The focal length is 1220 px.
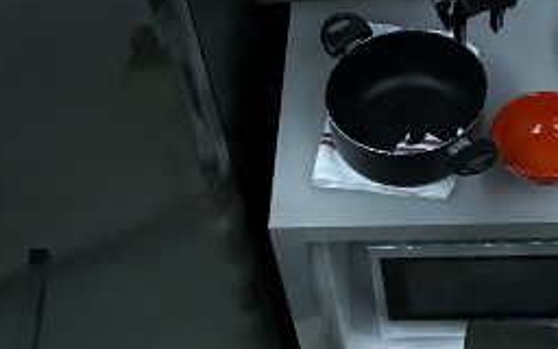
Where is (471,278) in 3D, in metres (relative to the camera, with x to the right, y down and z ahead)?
(0.314, 0.168, 1.965)

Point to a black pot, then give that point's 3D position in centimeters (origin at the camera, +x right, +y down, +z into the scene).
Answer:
(421, 86), at (22.8, -14.1, 193.9)

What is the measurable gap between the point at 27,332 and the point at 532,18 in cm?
106.0

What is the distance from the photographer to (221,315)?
6.972 feet

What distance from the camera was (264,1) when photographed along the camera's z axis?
211.1 cm

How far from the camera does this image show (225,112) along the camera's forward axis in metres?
1.879

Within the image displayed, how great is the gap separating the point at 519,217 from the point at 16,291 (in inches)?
34.58

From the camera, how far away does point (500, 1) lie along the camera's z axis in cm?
158.5

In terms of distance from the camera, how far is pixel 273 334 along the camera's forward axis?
223.0 cm

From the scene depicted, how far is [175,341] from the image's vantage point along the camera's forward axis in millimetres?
2201

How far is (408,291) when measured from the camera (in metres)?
2.010

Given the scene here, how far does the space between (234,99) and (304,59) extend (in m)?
0.151

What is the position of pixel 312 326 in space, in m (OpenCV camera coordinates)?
(0.057, 0.255, 2.043)

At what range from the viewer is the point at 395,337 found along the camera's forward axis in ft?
7.006
